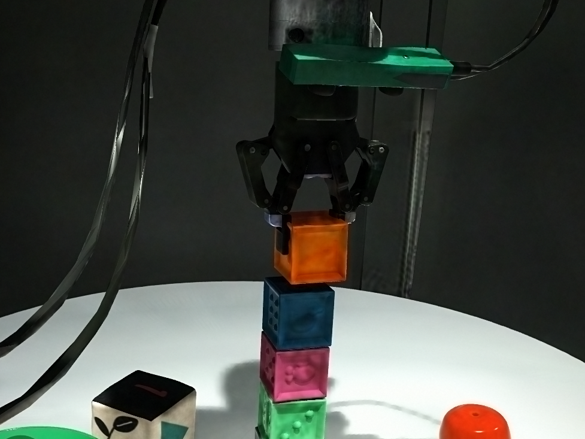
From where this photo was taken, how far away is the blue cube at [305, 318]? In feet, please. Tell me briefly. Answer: Depth: 2.1ft.
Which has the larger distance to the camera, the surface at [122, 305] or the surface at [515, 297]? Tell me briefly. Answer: The surface at [515, 297], it's more distant.
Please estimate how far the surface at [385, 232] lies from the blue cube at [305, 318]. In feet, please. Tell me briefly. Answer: 2.5ft
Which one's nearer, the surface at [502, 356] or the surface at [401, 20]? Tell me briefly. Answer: The surface at [502, 356] sits closer.
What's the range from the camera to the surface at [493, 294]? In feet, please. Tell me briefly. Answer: 4.7ft or so.
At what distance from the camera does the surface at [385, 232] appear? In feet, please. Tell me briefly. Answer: Roughly 4.6ft.
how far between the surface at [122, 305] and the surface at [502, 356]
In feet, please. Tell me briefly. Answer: Roughly 2.0ft in a straight line.
